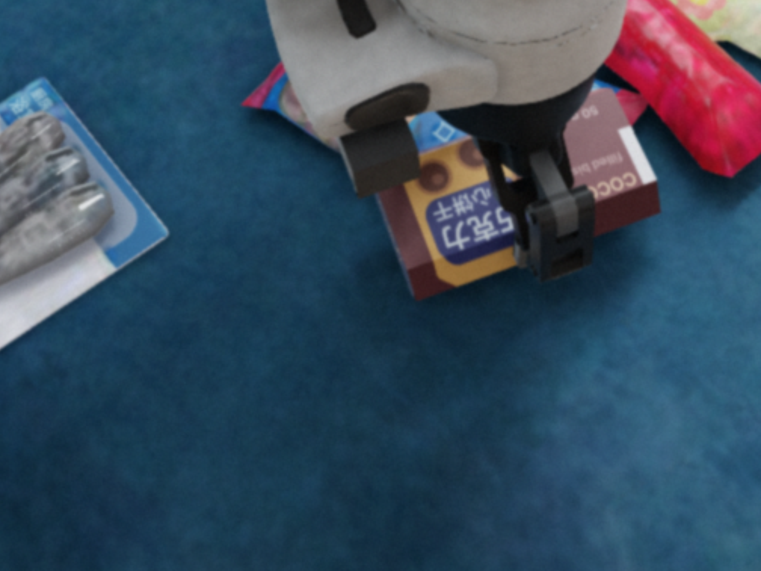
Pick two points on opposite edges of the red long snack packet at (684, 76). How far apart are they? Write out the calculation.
Physical span ≈ 5.0 cm
Opposite edges: (653, 110), (715, 43)
Span in the image = √((715 - 653)² + (110 - 43)²) = 91 px
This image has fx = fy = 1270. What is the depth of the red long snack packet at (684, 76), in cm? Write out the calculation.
Depth = focal length × physical span / span in the image = 1270 × 5.0 / 91 = 69.8 cm
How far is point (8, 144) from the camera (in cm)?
68.9
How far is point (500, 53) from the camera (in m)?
0.426
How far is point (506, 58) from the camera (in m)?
0.428
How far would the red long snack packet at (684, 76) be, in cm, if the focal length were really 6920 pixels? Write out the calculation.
Depth = focal length × physical span / span in the image = 6920 × 5.0 / 91 = 380.2 cm
